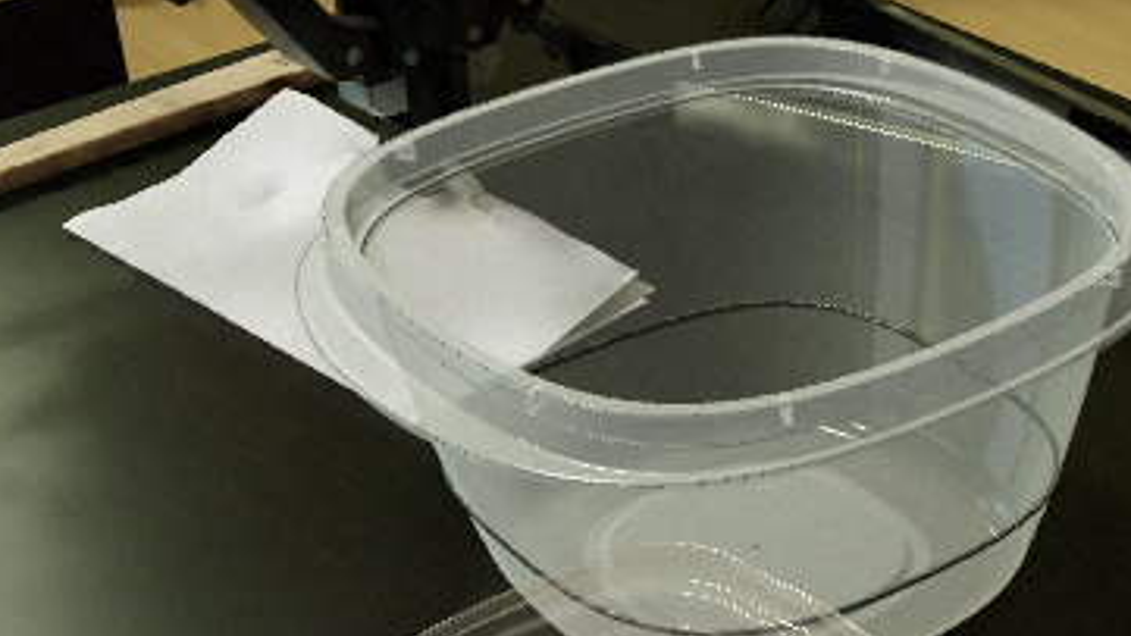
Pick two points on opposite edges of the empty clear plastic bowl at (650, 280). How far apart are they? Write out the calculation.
Real size ≈ 15.9 cm
Edges: (307, 249), (1087, 383)
Apparent size = sqrt((1087 - 307)^2 + (383 - 249)^2) = 791 px
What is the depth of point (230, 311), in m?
0.643
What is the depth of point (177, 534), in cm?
55.7
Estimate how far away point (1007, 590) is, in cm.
52.1
